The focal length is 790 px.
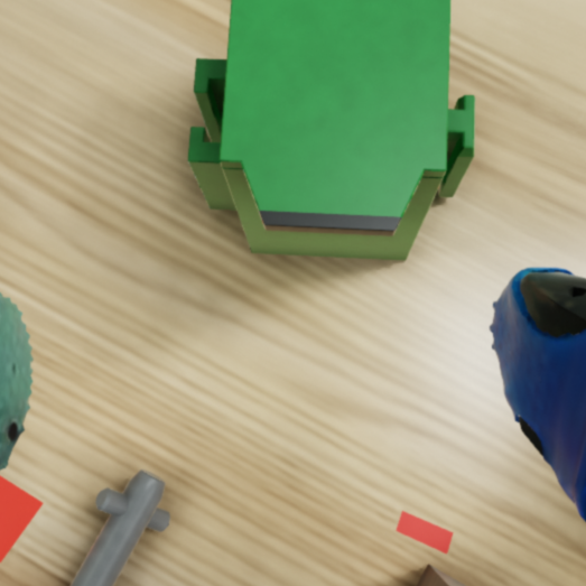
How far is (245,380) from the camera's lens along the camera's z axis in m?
0.23

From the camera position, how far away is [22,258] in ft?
0.78

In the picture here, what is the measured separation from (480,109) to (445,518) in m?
0.12

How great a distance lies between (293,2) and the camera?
0.17m

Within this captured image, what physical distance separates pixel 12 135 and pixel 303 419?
0.410 ft

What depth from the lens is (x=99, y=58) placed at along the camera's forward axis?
25.0cm

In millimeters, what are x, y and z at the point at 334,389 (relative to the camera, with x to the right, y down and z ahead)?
(12, 28, 227)

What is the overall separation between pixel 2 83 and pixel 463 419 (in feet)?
0.57

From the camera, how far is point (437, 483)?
0.724ft

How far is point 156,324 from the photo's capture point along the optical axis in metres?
0.23

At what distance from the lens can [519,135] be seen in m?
0.24

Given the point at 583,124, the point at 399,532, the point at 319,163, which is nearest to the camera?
the point at 319,163

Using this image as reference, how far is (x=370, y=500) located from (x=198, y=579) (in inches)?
2.08

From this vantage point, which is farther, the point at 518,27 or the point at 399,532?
the point at 518,27

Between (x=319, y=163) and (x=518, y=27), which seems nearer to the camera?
(x=319, y=163)

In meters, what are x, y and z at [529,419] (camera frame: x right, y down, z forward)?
(0.033, 0.018, 0.108)

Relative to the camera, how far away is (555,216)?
23.5cm
